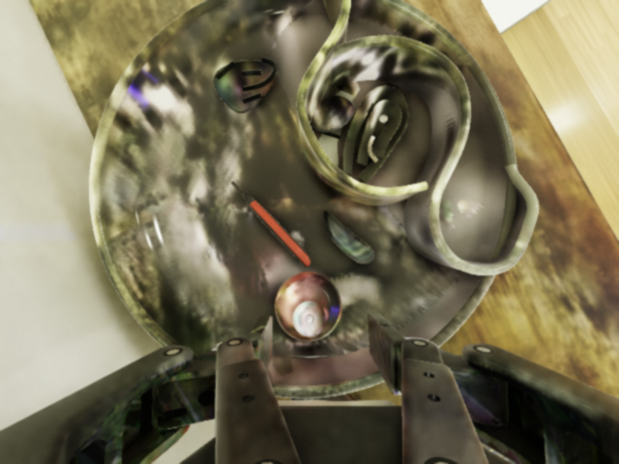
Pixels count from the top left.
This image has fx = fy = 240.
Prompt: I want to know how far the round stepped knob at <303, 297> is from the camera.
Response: 0.160 meters

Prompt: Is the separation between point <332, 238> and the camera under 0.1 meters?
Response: nope

